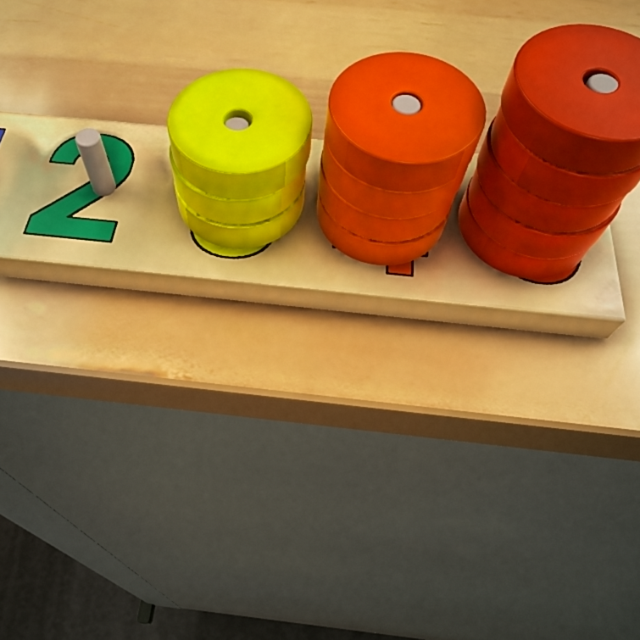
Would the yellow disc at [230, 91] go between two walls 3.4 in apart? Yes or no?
yes
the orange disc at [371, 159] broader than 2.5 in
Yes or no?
no
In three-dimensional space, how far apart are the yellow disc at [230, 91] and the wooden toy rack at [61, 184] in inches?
2.4
